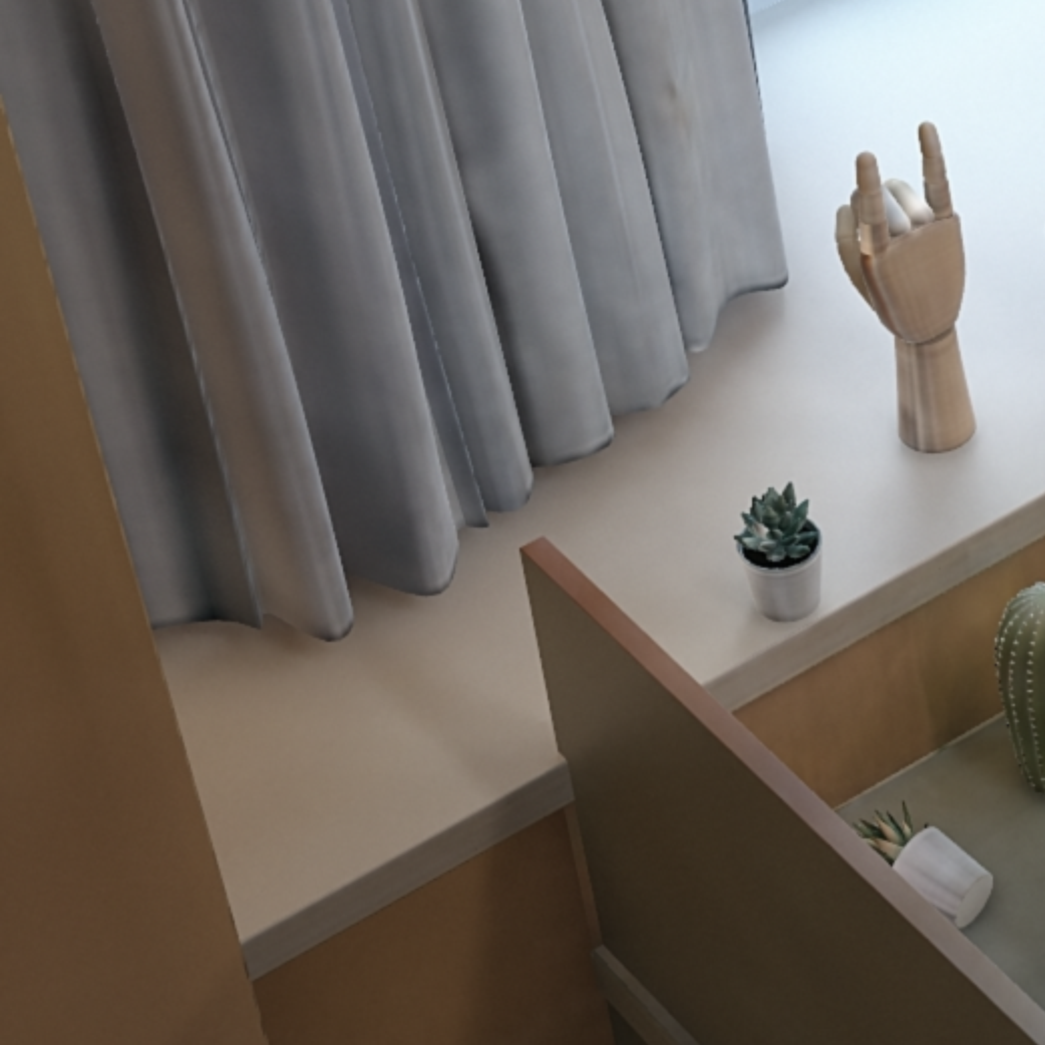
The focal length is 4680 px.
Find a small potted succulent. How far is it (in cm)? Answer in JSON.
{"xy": [779, 522], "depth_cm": 336.3}
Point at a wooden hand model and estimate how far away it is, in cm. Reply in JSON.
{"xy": [895, 231], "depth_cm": 340.2}
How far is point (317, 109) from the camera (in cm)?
316.4
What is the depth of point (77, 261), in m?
3.21
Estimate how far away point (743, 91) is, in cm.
352.7
